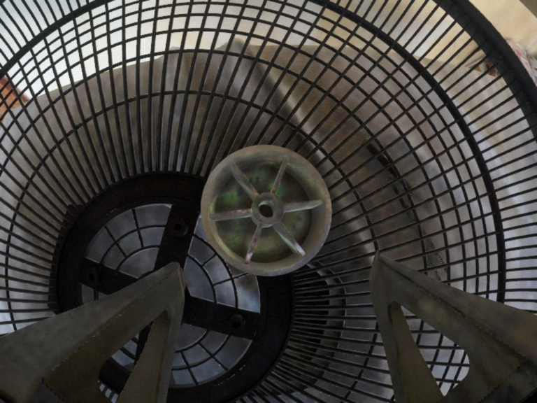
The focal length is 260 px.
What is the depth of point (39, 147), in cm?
14.5
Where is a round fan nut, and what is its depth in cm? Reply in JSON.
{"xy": [249, 217], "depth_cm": 11.3}
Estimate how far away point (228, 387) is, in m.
0.100
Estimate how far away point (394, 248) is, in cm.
12.0
